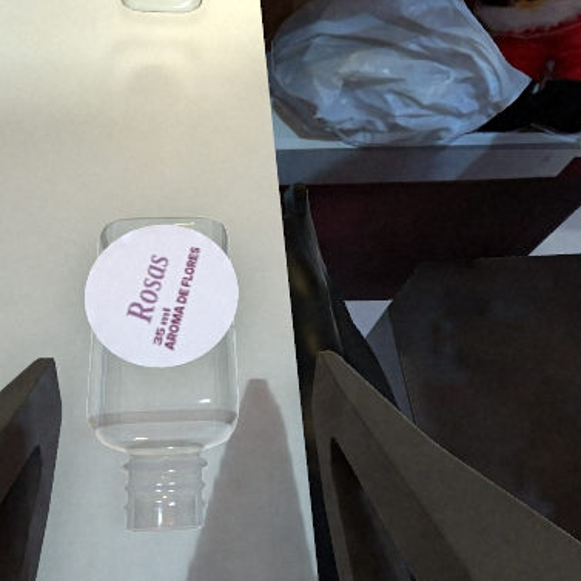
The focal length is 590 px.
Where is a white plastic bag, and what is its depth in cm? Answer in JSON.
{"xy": [350, 76], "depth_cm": 57.1}
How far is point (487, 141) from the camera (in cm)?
64.3
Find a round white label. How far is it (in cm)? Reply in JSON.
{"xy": [171, 278], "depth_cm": 11.7}
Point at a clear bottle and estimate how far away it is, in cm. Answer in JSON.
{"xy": [122, 407], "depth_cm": 10.5}
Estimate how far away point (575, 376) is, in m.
0.715
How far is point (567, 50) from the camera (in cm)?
64.5
